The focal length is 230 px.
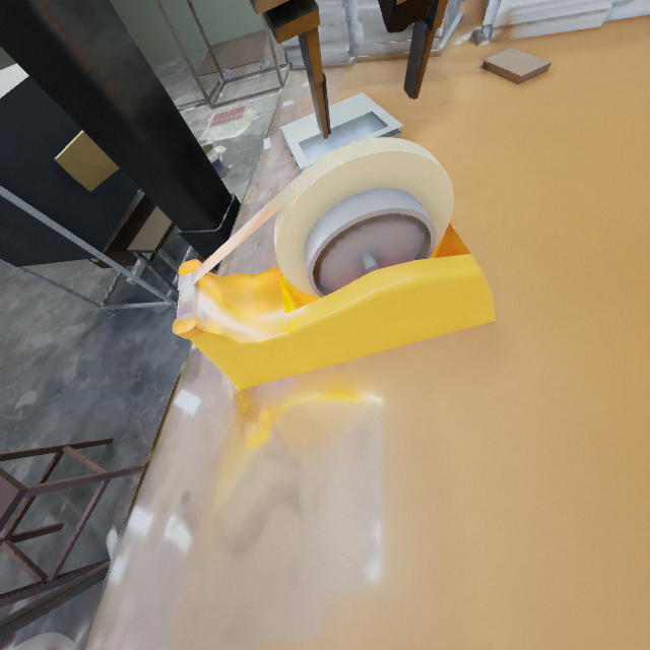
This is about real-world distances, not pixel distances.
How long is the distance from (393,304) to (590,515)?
0.156 metres

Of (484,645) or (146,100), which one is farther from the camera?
(146,100)

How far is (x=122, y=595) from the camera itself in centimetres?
15.3

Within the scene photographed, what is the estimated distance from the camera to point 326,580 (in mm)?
135

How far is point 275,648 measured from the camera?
0.419ft

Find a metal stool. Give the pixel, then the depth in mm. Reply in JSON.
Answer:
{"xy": [60, 595], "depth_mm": 538}

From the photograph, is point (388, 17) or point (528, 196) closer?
point (388, 17)

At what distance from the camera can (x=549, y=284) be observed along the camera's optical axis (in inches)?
7.08

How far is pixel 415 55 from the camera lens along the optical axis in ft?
0.576

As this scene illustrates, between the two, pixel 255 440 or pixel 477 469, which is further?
pixel 255 440

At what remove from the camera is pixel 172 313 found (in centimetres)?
156.9

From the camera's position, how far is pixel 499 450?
0.472ft

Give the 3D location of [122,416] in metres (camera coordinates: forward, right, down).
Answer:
(1.312, -1.163, 0.528)

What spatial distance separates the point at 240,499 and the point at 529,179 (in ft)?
1.249

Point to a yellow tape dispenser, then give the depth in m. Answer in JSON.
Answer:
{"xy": [448, 296], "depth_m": 0.143}

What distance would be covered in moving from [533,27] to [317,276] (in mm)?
523

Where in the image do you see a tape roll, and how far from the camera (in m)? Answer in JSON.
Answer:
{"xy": [375, 228], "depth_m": 0.121}

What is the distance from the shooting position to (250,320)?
0.157 meters

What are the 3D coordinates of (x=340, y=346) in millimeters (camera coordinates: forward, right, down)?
(169, 12, 16)

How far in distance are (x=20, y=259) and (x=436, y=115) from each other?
1933mm
